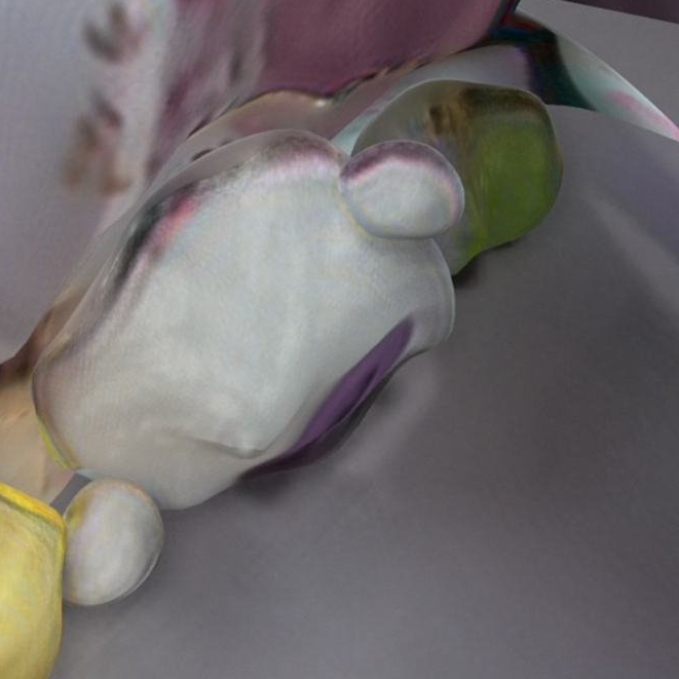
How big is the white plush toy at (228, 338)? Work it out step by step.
True size: about 19.9 cm
Opposite edges: (90, 478), (481, 83)
Size in pixels = sqrt((481 - 90)^2 + (478 - 83)^2) = 556 px
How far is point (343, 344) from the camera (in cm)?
31.5
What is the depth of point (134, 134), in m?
0.260
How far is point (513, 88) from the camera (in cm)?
41.4
